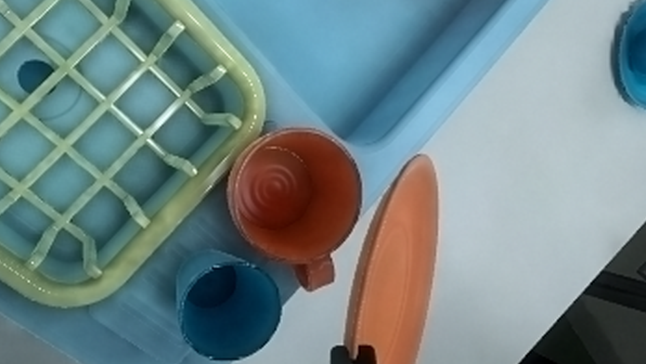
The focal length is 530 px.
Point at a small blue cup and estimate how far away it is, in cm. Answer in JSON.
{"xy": [221, 307], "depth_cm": 25.5}
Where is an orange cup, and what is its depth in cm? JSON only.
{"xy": [277, 194], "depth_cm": 26.0}
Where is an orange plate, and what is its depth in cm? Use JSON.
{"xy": [409, 264], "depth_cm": 20.5}
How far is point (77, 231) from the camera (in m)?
0.280
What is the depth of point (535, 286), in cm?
48.3
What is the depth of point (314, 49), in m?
0.319
